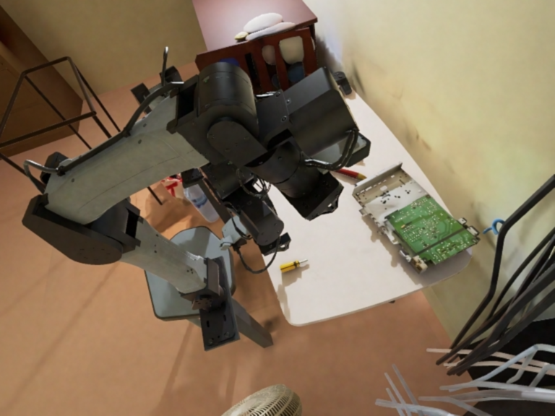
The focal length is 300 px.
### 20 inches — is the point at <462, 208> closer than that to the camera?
No.

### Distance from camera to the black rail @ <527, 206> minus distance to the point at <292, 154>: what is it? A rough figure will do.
7 inches.

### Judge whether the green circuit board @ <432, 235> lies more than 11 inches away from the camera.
Yes.

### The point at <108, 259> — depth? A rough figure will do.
15 inches.

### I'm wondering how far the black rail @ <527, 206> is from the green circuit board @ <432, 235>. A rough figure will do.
7 inches.

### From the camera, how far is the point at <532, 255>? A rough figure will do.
21 inches.

